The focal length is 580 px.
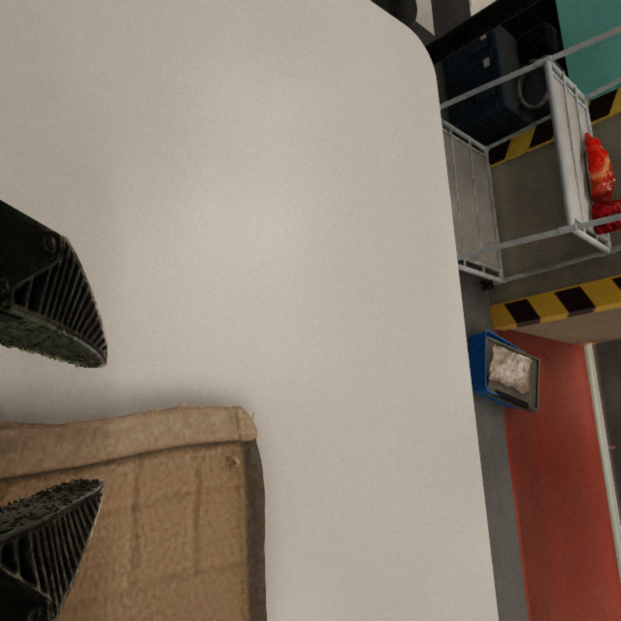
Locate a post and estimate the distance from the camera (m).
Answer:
(475,25), 1.760 m

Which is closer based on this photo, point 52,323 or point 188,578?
point 52,323

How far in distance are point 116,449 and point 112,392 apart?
33mm

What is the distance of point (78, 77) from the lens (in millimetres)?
279

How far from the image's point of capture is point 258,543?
0.278m

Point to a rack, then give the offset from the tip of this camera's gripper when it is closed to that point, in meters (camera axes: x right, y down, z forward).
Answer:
(561, 91), offset (0.836, -0.702, 1.552)

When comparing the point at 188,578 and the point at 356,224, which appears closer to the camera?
the point at 188,578

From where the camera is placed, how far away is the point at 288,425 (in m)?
0.324

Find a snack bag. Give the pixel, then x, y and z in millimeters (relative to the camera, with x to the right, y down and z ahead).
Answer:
(603, 173), at (864, -406, 1704)

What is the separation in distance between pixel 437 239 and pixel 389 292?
8.5 cm

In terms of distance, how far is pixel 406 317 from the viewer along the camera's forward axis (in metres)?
0.418

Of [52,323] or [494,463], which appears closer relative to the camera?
[52,323]

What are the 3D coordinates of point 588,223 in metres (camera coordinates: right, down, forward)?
(0.752, -0.235, 1.561)

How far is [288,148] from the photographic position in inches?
14.53

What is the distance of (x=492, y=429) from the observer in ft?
6.520

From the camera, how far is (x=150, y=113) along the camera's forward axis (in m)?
0.303

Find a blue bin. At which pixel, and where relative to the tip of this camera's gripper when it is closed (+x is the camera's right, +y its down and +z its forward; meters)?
(496, 365), offset (0.700, 0.146, 1.740)

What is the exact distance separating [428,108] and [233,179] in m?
0.243

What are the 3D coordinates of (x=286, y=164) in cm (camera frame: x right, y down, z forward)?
(-1.5, -9.2, 36.5)

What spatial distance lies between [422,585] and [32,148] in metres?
0.338

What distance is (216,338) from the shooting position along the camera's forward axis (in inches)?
11.93
